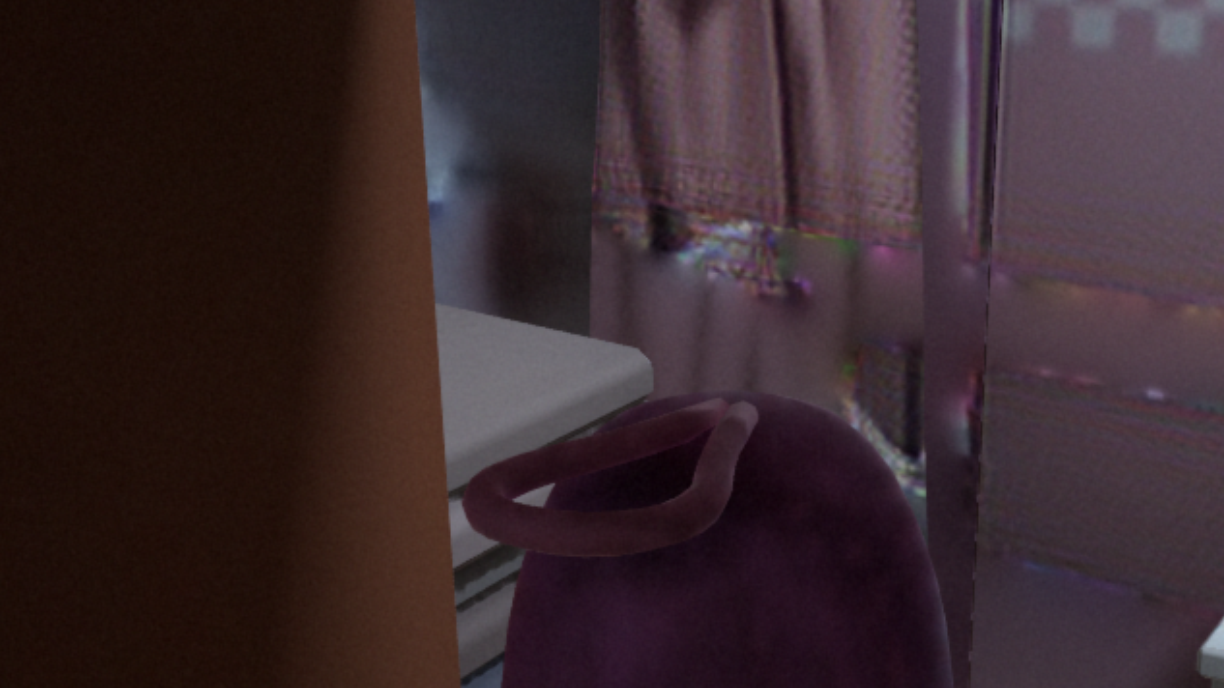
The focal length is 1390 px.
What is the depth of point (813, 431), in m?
0.106
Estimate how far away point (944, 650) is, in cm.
10.7
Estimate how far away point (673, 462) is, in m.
0.101
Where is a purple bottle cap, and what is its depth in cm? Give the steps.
Location: (729, 663)
Endpoints: (503, 672), (943, 614)
Size in the image = √((943 − 503)² + (672 − 614)²) = 444 px
Physical size ≈ 3.3 cm
Distance from the camera = focal length × physical size ÷ size in the image = 1390 × 3.3 ÷ 444 = 10.3 cm
